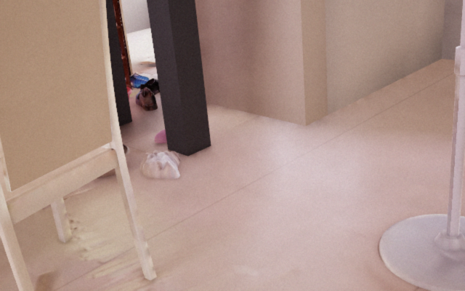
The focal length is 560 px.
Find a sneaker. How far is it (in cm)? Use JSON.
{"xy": [149, 99], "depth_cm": 308.1}
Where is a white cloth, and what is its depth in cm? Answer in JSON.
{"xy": [157, 163], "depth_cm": 228.7}
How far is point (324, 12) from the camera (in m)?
2.598
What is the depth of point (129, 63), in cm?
386.9
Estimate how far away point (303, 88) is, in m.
2.615
